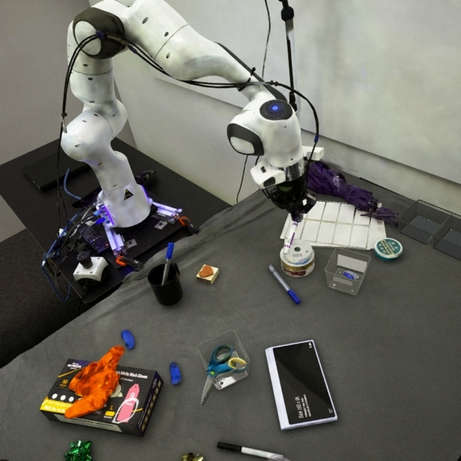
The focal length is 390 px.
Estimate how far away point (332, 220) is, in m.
1.300
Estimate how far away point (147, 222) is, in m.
1.413
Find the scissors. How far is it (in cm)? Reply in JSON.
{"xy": [216, 369], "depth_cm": 88.1}
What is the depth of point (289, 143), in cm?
85.0
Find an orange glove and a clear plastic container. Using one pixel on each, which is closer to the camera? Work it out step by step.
Orange glove: at (96, 373), depth ≈ 89.0 cm
Clear plastic container: at (347, 263), depth ≈ 111.6 cm
Compare the depths: 89.0 < 111.6
Closer: orange glove
